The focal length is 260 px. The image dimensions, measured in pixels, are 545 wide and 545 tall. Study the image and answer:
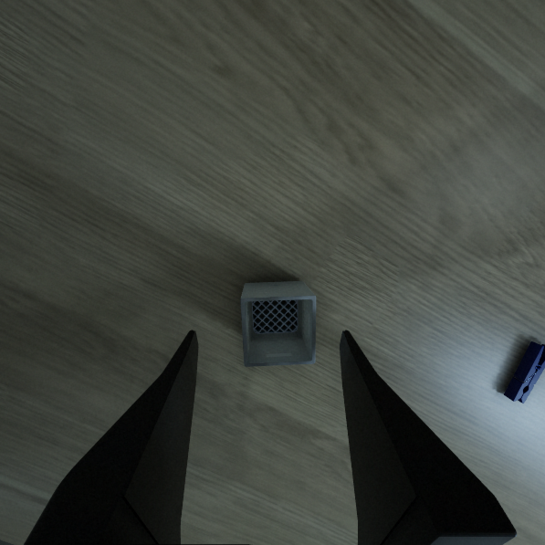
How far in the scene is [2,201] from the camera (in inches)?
6.01

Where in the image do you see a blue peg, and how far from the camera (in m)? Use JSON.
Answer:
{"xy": [533, 370], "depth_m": 0.180}

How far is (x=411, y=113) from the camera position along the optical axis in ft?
0.521

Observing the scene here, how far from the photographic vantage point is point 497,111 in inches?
6.35

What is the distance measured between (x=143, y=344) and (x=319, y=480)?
175 mm

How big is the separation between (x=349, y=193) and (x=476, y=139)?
0.080 metres

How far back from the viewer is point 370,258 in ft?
0.559

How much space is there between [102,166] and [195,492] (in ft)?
0.800

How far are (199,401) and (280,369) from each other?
0.064 m

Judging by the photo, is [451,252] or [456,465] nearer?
[456,465]

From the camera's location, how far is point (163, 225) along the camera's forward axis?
0.160 metres

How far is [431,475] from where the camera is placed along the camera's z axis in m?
0.072

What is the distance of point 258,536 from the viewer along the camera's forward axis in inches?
7.95

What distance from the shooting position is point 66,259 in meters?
0.160

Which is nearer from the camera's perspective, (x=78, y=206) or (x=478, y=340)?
(x=78, y=206)

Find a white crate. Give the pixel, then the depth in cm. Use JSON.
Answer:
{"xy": [256, 343], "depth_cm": 16.1}

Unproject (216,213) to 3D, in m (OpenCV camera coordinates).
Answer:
(-0.035, -0.035, 0.161)

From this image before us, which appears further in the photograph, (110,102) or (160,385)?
(110,102)

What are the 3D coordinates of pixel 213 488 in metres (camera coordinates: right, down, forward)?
(-0.048, 0.175, 0.192)
